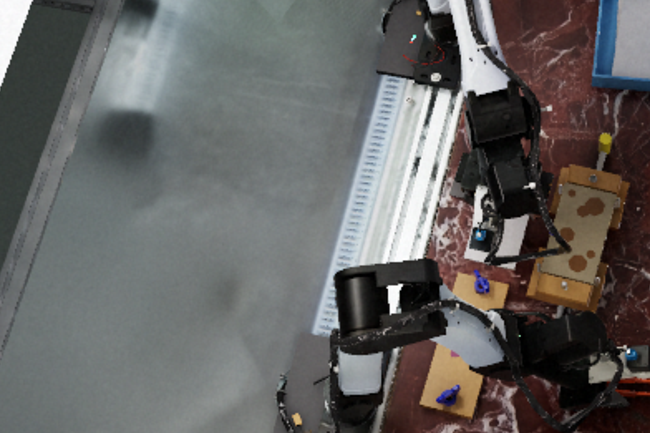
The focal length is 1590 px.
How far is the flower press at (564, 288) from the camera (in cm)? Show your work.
Actual size ≈ 10.2 cm
Endpoints: (529, 286), (601, 292)
Size in pixels = √((601 − 529)² + (292 − 286)²) = 72 px
Depth = focal length × actual size / size in pixels = 1590 × 10.2 / 72 = 225.2 cm
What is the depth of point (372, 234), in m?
2.331
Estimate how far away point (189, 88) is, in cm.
244.0
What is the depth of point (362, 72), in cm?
243.0
